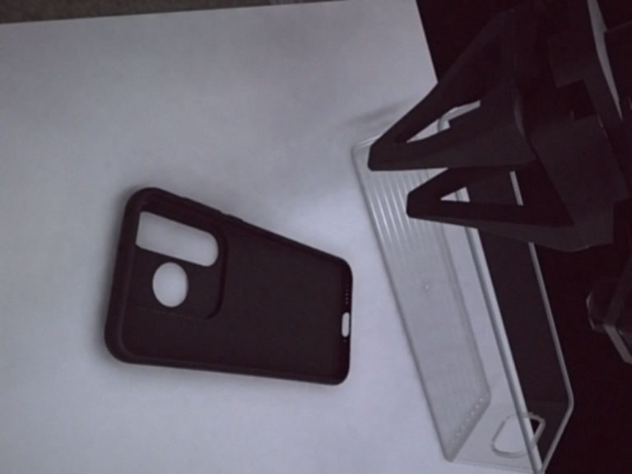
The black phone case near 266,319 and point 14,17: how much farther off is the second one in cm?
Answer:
Looks like 55.3 centimeters.
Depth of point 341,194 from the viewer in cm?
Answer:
I'd estimate 39.4 centimeters.
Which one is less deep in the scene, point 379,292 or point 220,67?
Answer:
It's point 220,67.
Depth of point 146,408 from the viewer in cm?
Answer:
Estimated at 26.3 centimeters.
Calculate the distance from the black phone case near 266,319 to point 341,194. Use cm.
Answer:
I'd say 11.2 centimeters.
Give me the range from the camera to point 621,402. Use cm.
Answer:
It's 149.3 centimeters away.
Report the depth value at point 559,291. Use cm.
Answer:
The camera is 146.3 centimeters from point 559,291.
